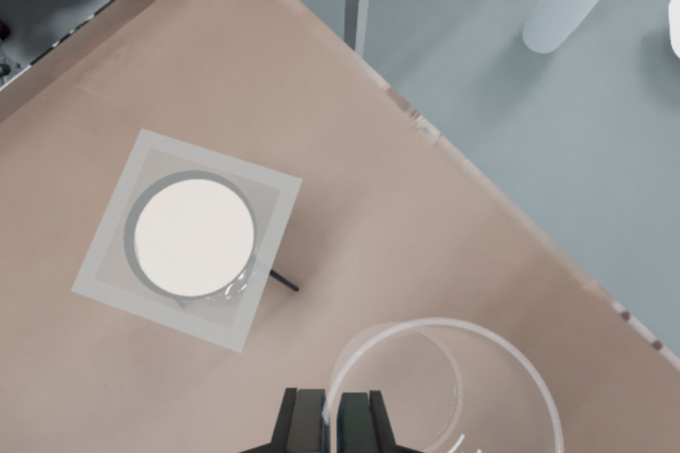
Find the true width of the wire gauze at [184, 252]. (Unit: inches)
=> 4.9 inches
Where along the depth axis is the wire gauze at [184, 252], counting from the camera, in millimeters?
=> 287 millimeters
